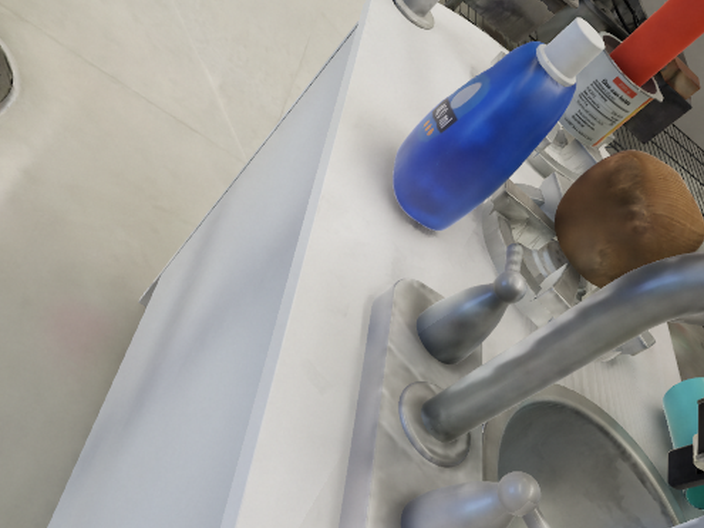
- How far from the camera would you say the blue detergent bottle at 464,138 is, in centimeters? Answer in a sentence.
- The camera is separated from the blue detergent bottle at 464,138 by 37 cm.
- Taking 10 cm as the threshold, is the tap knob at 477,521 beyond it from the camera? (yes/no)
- yes
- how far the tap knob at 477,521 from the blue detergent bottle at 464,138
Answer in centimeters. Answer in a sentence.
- The 3D distance between the tap knob at 477,521 and the blue detergent bottle at 464,138 comes to 20 cm.
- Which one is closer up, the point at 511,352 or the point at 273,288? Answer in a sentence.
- Measured from the camera, the closer of the point at 511,352 and the point at 273,288 is the point at 511,352.
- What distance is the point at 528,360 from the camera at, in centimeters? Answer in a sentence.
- The distance between the lens and the point at 528,360 is 26 cm.
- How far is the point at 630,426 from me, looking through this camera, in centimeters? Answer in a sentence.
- Looking through the camera, the point at 630,426 is about 43 cm away.
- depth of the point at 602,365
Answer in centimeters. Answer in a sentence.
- From the lens, the point at 602,365 is about 45 cm away.
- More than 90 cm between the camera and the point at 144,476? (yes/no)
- no
